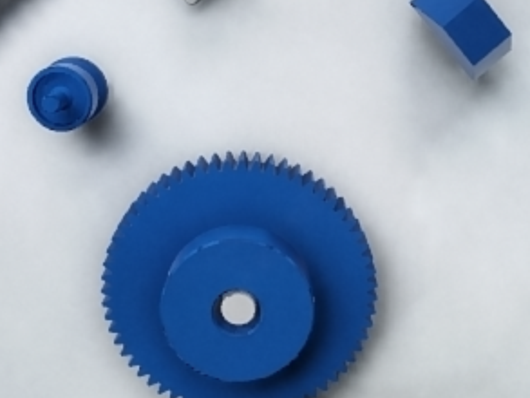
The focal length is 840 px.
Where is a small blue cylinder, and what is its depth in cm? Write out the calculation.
Position in the image: (60, 98)
Edges: (52, 63), (83, 124)
Size in pixels = √((83 - 52)² + (124 - 63)²) = 68 px
Real size ≈ 1.4 cm
Depth = focal length · real size / size in pixels = 840 · 1.4 / 68 = 17.3 cm
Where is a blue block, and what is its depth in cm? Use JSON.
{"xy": [460, 9], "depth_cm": 15.9}
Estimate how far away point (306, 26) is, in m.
0.185
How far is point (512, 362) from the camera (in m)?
0.206
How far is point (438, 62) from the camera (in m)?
0.187
